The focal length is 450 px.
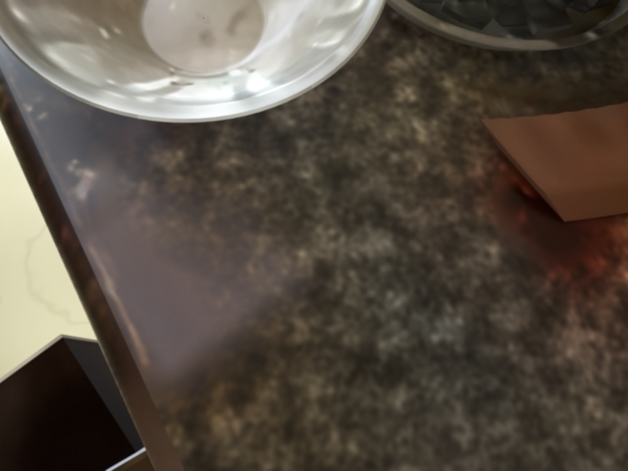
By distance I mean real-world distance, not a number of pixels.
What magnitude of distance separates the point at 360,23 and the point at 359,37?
0.011m

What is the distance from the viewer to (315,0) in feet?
1.028

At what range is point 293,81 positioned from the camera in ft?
0.822

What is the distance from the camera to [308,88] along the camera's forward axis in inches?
9.67

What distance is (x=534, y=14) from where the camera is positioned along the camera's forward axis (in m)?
0.351

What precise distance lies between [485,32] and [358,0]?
0.131 meters

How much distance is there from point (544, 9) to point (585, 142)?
11.2cm

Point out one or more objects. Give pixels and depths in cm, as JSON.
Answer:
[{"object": "reddish-brown strip", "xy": [602, 165], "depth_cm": 32.1}]

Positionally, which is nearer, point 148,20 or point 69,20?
point 69,20

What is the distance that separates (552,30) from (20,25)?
36.4cm

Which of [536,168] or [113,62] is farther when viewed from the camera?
[536,168]

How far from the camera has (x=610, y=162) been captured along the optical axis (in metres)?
0.323

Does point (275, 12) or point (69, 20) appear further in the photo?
point (275, 12)

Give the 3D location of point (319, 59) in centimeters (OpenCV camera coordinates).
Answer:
(0.3, -10.3, 26.5)

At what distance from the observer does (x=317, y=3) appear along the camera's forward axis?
311 mm

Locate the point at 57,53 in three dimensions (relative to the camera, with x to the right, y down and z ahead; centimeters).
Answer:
(-14.6, -10.4, 25.3)

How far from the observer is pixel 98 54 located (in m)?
0.283

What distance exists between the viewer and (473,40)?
0.328 m
